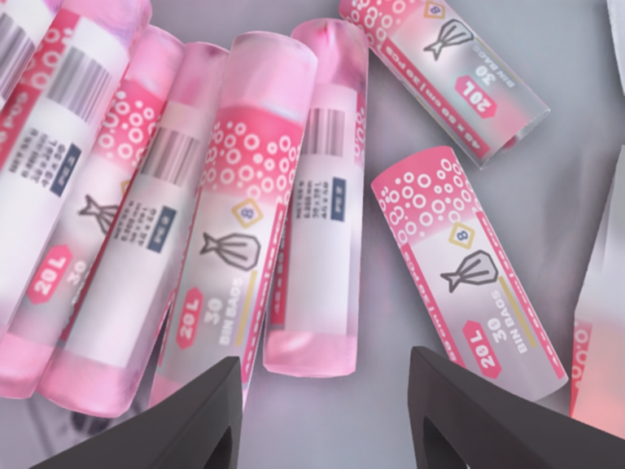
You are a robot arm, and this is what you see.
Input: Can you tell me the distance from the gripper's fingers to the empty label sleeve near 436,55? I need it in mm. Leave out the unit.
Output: 117
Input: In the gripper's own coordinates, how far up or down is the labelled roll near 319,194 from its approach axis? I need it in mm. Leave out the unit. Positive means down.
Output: -21
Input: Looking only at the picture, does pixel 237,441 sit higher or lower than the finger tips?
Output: lower
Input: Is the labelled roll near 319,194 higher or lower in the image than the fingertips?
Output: higher
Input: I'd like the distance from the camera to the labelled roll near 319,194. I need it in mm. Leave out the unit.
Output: 162
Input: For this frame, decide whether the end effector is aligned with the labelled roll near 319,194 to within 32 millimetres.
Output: yes
